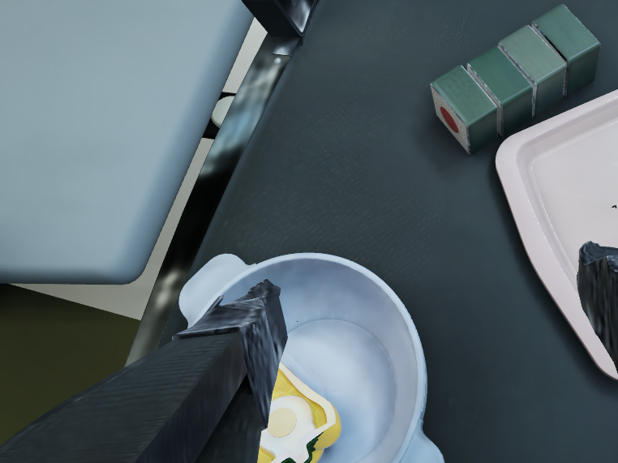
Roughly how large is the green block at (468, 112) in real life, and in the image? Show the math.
True size: about 5.1 cm
Edge pixels: (439, 77), (492, 141)
Apparent size = sqrt((492 - 439)^2 + (141 - 77)^2) = 83 px
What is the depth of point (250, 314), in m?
0.121
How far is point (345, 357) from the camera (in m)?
0.335
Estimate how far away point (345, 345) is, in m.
0.338
